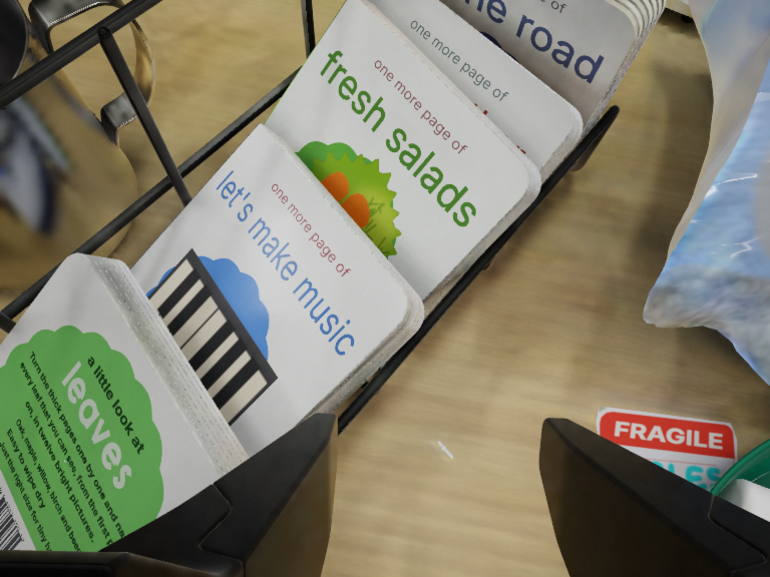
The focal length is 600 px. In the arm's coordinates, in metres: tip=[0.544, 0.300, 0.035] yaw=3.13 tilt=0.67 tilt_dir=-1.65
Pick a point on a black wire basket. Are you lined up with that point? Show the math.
Black wire basket: pixel (111, 23)
Where the gripper would land, going straight down: (394, 489)
Error right in the picture ≈ -0.078 m
Error up in the picture ≈ 0.097 m
Picture right, in the arm's axes = (cos(yaw), sin(yaw)) = (cos(3.13), sin(3.13)) = (-1.000, 0.012)
Picture up, in the arm's axes = (-sin(yaw), cos(yaw)) = (-0.012, -1.000)
Move = error right · picture right + error up · picture up = -0.078 · (-1.000, 0.012) + 0.097 · (-0.012, -1.000) = (0.077, -0.098) m
New position = tip + move = (0.544, 0.300) + (0.077, -0.098) = (0.621, 0.202) m
Distance to move = √(0.077² + (-0.098)²) = 0.125 m
Lined up (within 0.02 m)? 0.125 ≥ 0.02, so no
